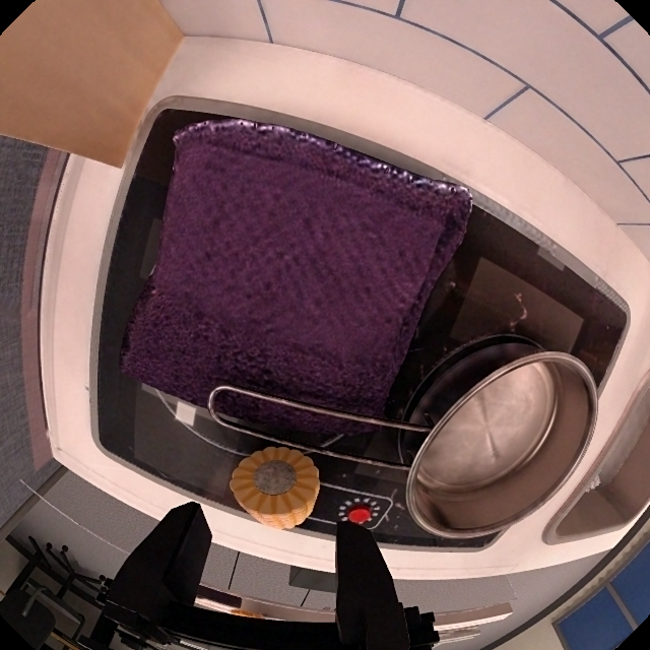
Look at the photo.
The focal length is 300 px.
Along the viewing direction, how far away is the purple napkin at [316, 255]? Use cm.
9.2 cm
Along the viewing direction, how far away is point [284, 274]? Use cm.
9.1 cm
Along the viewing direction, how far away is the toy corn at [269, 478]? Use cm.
10.9 cm
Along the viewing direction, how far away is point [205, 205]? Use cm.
8.1 cm
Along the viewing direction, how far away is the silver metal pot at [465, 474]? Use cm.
13.3 cm
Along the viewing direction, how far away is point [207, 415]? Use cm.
12.5 cm
